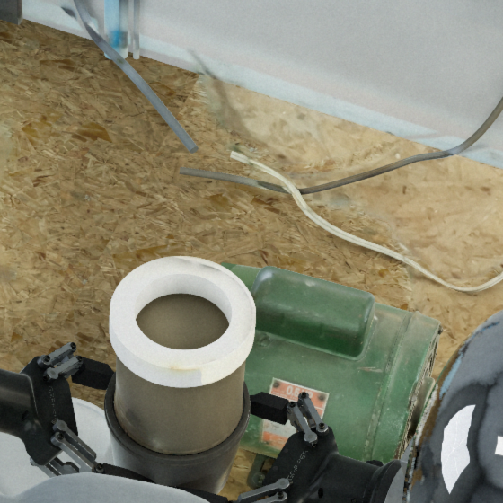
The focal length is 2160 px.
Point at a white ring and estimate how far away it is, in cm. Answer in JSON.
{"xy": [206, 369], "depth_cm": 166.9}
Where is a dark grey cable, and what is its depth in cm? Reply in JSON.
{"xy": [368, 174], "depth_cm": 226.7}
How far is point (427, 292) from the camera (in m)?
2.21
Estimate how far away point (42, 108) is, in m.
2.30
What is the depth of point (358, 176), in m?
2.26
